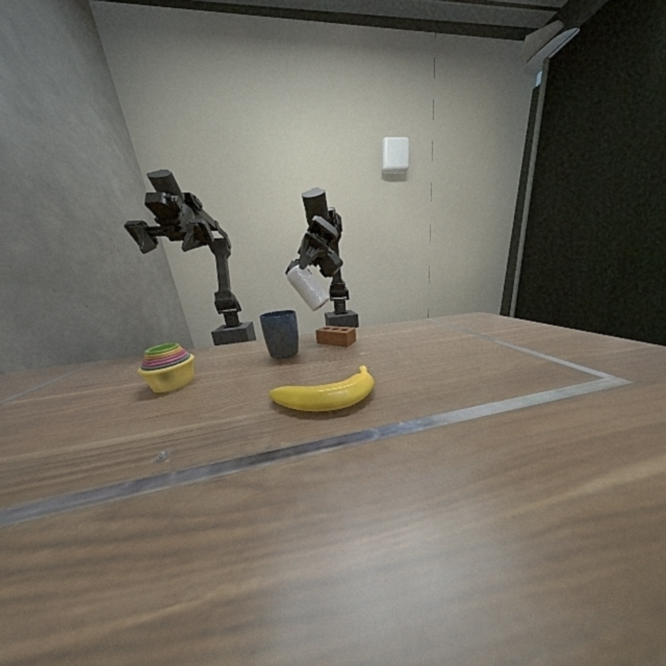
For my lab report, what is the width of the dark blue cup at x=274, y=324? Measure in inches. Reply in plain English.
Answer: Approximately 3.1 inches.
Tell me which of the dark blue cup at x=274, y=324 and the brown block sits nearer to the lens. Reply in plain English.
Answer: The dark blue cup, it seems.
